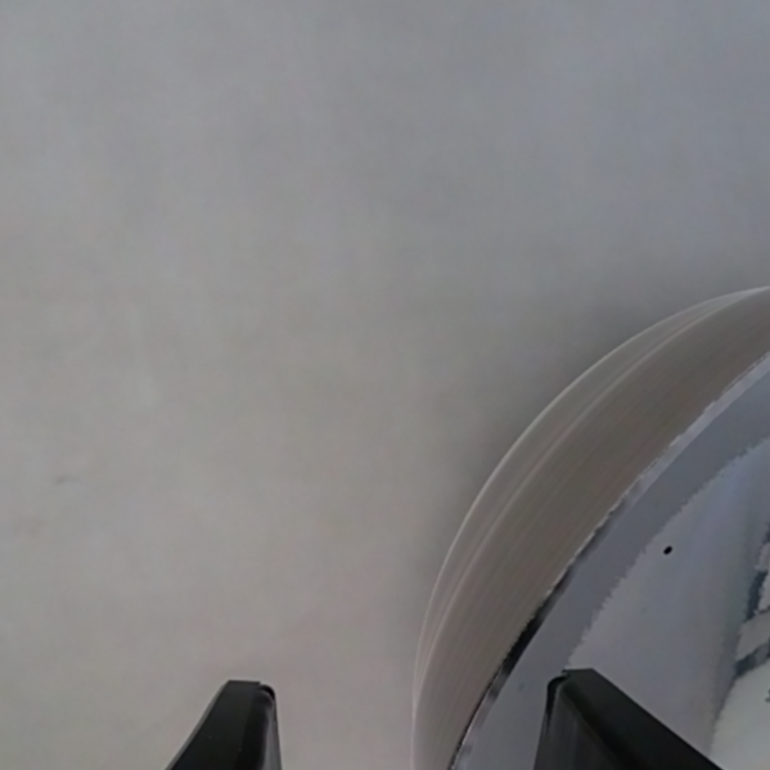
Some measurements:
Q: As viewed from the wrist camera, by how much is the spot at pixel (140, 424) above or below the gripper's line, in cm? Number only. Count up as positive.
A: +2.5
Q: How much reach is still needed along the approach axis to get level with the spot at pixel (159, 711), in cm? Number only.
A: 5.5
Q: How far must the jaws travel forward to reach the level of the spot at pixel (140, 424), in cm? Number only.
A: 5.5
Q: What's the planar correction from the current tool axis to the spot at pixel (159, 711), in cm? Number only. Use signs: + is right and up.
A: [-5.1, -4.6]
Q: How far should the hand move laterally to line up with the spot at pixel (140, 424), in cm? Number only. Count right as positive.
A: -4.8
